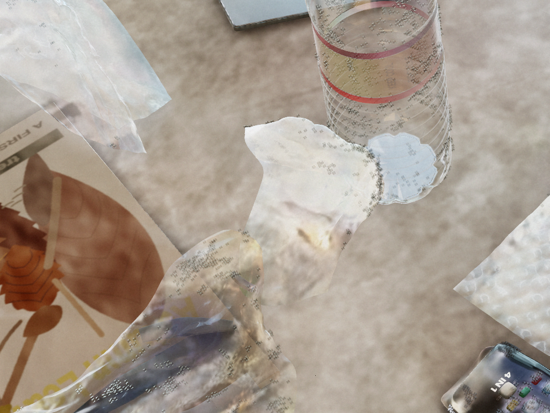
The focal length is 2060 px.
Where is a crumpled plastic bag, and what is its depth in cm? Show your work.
Pixel: (316, 177)
Endpoints: (314, 123), (314, 295)
Span in pixels = 295 - 123 = 172 px
Physical span: about 9.2 cm
Depth = focal length * physical span / span in pixels = 2060 * 9.2 / 172 = 110.2 cm
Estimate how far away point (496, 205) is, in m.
1.103
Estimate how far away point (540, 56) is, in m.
1.159
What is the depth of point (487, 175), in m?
1.115
